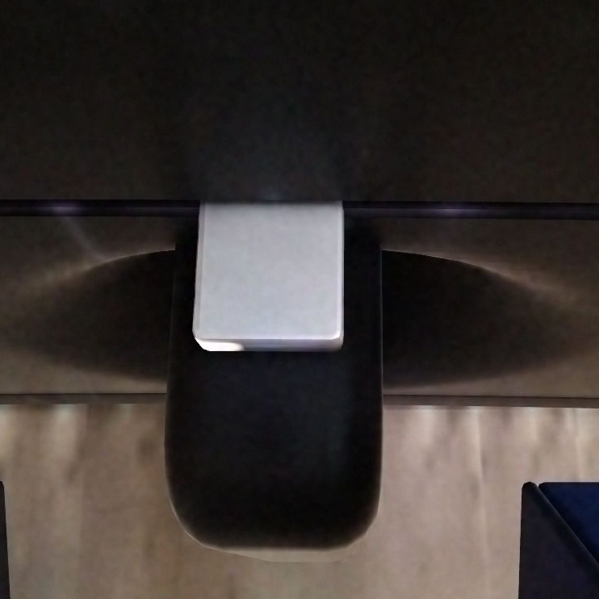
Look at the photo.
(1) Where does the spot at (145, 358) lie vertically with respect to the gripper's line of approach, according to the wrist camera?
Solution: Up by 4 millimetres
(2) What's the left-right and up-down distance between where the gripper is pointing and the spot at (554, 226)?
[A] left by 41 millimetres / down by 41 millimetres [B] right by 41 millimetres / up by 41 millimetres [C] right by 41 millimetres / down by 41 millimetres [D] left by 41 millimetres / up by 41 millimetres
Solution: B
(3) Please estimate how far the spot at (145, 358) lies ahead of the gripper tips along its pointing axis.
[A] 107 millimetres [B] 59 millimetres [C] 196 millimetres
Solution: A
